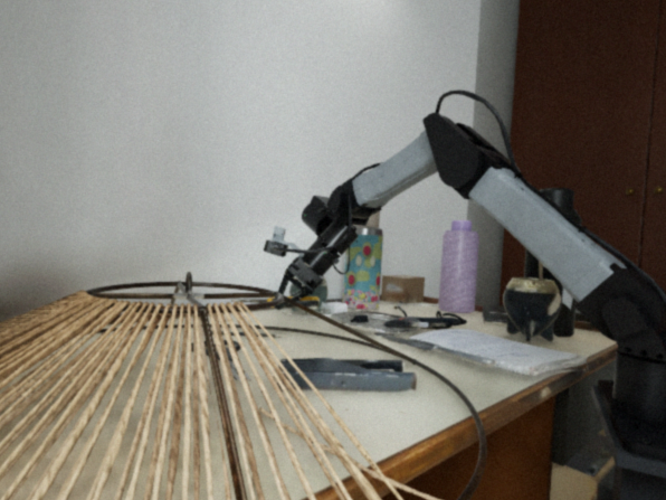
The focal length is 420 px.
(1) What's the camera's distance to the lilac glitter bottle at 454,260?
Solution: approx. 108.3 centimeters
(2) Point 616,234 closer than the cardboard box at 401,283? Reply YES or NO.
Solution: NO
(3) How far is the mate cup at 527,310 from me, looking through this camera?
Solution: approx. 76.2 centimeters
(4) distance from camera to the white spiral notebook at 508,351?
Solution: approx. 65.5 centimeters
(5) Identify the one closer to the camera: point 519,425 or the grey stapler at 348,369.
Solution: the grey stapler at 348,369
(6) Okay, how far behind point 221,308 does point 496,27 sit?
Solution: approx. 134.0 centimeters
